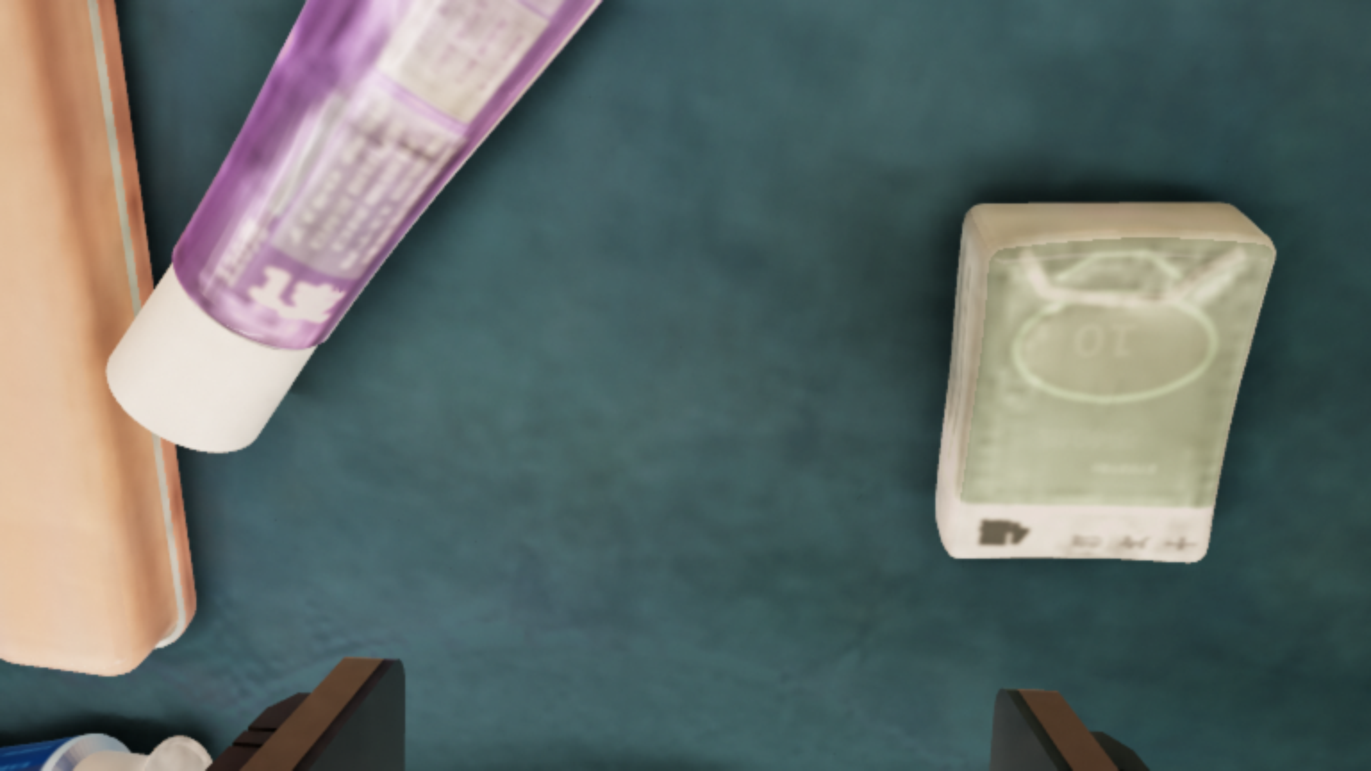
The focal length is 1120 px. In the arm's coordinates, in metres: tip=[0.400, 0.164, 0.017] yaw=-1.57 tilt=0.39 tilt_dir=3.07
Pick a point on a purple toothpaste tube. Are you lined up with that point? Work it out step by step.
Purple toothpaste tube: at (347, 66)
Where the gripper would land: (730, 342)
Gap right in the image ≈ -0.069 m
Gap up in the image ≈ 0.064 m
Image right, in the arm's axes = (cos(yaw), sin(yaw)) = (cos(-1.57), sin(-1.57)) = (0.001, -1.000)
Image up, in the arm's axes = (-sin(yaw), cos(yaw)) = (1.000, 0.001)
Move = gap right × image right + gap up × image up = -0.069 × (0.001, -1.000) + 0.064 × (1.000, 0.001) = (0.064, 0.069) m
Goal = tip + move = (0.400, 0.164) + (0.064, 0.069) = (0.464, 0.233) m
Length of the move = √(0.064² + 0.069²) = 0.094 m
Lined up (within 0.02 m)? 0.094 ≥ 0.02, so no
